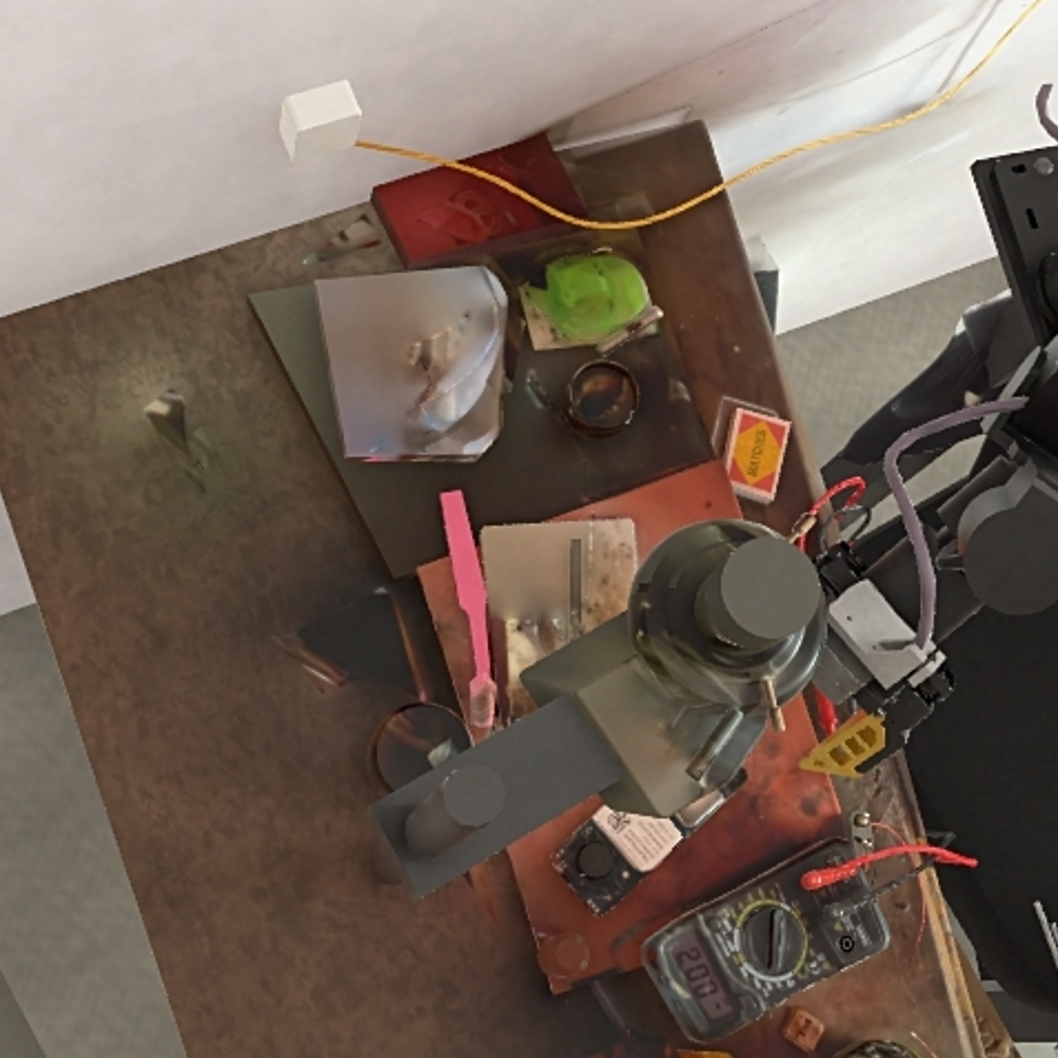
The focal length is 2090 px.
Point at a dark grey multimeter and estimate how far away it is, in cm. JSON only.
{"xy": [766, 968], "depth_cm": 115.0}
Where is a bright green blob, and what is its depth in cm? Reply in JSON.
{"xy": [580, 307], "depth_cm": 125.9}
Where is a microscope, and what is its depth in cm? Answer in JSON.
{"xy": [662, 728], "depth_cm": 103.7}
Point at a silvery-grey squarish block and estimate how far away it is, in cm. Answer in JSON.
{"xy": [400, 364], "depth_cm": 120.0}
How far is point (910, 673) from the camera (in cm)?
108.8
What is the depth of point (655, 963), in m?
1.139
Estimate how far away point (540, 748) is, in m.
1.024
